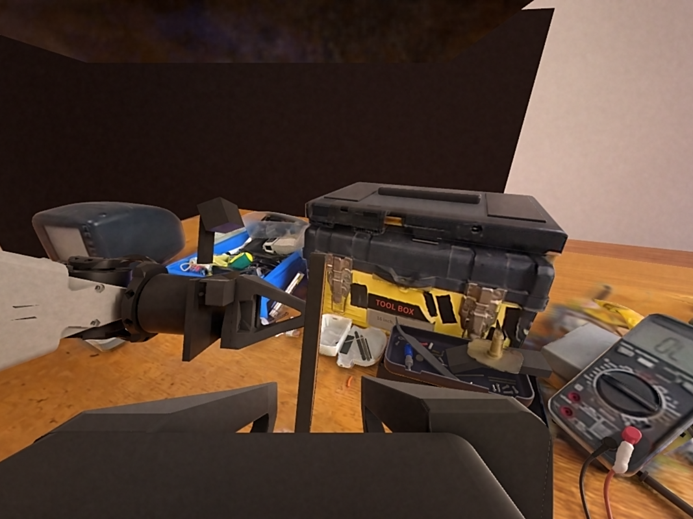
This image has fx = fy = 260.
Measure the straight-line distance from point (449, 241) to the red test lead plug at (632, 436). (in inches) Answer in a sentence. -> Point (449, 241) and the red test lead plug at (632, 436) are 10.0 in apart.
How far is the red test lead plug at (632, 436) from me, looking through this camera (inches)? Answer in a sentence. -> The z-distance from the camera to the red test lead plug at (632, 436) is 10.1 in.
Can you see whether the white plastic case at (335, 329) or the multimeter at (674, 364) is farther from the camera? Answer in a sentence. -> Between the white plastic case at (335, 329) and the multimeter at (674, 364), the greater distance from the camera belongs to the white plastic case.
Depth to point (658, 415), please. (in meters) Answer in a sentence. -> The camera is separated from point (658, 415) by 0.271 m.
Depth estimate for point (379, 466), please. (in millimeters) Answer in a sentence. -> The distance between the lens and point (379, 466) is 36 mm.
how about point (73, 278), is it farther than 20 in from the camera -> No
